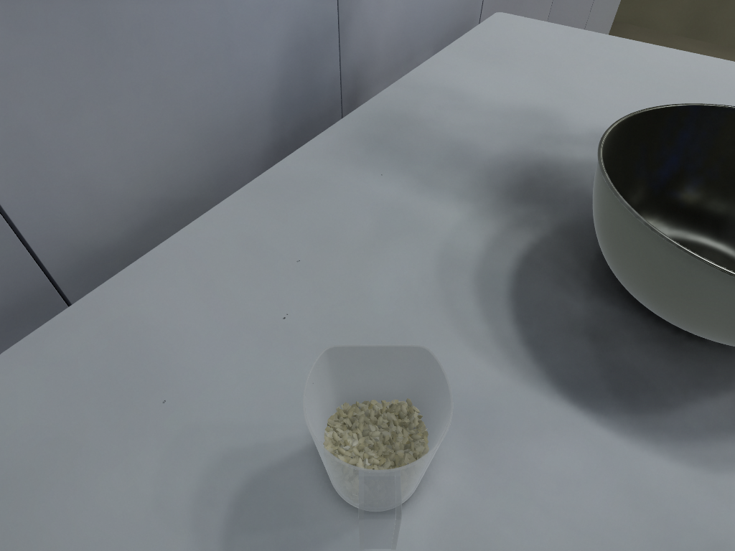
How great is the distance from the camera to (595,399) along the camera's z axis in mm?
298

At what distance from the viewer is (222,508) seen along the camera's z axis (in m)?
0.253

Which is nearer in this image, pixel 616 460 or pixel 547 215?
pixel 616 460

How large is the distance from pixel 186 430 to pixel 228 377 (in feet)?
0.133

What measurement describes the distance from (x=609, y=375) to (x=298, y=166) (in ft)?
1.099

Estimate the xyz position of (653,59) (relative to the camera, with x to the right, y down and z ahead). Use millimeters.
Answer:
(405, -306, 660)

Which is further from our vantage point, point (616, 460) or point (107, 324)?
point (107, 324)

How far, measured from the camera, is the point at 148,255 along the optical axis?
386 mm

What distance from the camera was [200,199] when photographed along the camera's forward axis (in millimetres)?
494

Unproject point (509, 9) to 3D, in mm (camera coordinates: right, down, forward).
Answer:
(282, -527, 924)

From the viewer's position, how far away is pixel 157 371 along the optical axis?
0.311m

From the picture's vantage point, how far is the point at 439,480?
263 mm

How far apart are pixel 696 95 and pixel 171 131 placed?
0.619 metres

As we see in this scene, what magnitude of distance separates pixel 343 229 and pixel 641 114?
0.835ft

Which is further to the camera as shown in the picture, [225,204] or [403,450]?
[225,204]

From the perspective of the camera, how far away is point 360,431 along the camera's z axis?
254 millimetres

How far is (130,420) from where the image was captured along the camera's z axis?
28.7 cm
